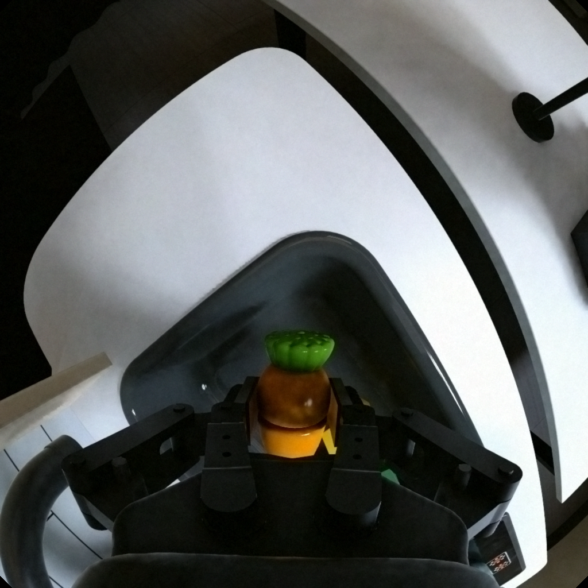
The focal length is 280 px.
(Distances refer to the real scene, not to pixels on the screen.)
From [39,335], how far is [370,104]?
0.836 meters

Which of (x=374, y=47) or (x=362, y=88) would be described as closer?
(x=374, y=47)

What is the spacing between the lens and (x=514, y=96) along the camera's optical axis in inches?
8.48

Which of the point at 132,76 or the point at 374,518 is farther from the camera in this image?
the point at 132,76

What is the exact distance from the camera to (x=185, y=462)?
0.296 ft

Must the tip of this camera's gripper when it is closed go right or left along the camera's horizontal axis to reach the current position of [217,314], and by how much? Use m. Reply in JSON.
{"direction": "left", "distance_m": 0.038}

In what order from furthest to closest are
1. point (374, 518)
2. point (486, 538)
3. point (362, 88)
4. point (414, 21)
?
point (362, 88) → point (414, 21) → point (486, 538) → point (374, 518)

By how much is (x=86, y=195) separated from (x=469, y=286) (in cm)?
23.4

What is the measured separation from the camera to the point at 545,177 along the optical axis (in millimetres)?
226

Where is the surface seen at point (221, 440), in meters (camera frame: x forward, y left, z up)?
(0.072, 0.021, -0.043)

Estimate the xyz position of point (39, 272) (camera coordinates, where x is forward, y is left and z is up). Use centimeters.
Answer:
(14.2, 18.3, 1.5)

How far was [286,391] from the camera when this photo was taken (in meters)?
0.119

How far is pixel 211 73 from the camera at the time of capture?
125 millimetres

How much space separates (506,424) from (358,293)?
14.5cm

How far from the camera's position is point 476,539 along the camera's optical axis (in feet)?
0.491

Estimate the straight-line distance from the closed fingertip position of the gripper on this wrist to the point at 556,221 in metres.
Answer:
0.368

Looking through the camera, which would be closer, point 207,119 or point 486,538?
point 207,119

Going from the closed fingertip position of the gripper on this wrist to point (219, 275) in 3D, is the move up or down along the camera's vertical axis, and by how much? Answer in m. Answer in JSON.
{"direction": "up", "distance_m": 0.065}

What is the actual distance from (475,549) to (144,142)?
1.422 ft

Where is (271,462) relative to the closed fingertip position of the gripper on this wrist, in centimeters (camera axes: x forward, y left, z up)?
(-7.1, 0.6, 0.7)

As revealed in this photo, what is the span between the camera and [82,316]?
0.471 feet

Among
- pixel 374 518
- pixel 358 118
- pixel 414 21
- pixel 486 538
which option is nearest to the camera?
pixel 374 518

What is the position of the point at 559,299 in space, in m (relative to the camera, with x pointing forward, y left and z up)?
(0.241, -0.333, -0.007)

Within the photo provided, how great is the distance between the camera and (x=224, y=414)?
0.320ft

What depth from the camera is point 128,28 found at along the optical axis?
0.610 meters

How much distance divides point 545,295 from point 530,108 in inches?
9.30

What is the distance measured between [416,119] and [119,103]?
36.93 inches
